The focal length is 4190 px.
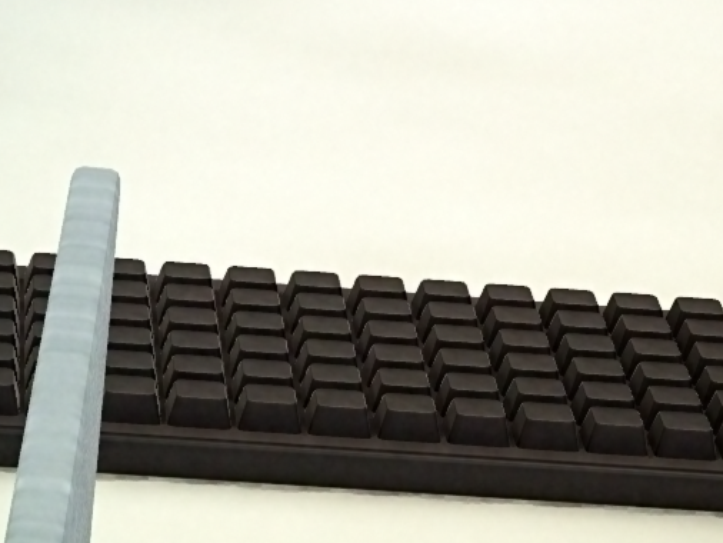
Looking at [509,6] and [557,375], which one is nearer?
[557,375]

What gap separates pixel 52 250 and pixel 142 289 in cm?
9.1

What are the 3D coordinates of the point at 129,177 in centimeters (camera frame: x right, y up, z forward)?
(-7.5, 3.0, 135.8)

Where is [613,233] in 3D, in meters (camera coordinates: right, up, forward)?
(0.082, 0.012, 1.354)

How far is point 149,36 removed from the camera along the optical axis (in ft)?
4.962

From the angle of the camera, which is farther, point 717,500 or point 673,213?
point 673,213

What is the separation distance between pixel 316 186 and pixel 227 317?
0.584ft

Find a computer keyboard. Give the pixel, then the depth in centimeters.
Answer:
(713, 436), 115.6 centimeters

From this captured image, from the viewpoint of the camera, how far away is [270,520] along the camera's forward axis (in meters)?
1.101

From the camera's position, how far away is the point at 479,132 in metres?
1.443

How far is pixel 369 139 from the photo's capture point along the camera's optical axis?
56.02 inches

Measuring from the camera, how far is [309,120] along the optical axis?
1.436 metres

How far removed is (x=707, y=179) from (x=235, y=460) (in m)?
0.347

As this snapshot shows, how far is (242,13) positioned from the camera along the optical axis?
5.094 feet

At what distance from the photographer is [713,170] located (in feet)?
4.688

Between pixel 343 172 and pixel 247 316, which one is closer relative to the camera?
pixel 247 316

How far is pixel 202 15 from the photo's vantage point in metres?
1.546

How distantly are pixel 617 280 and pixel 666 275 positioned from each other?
0.019 m
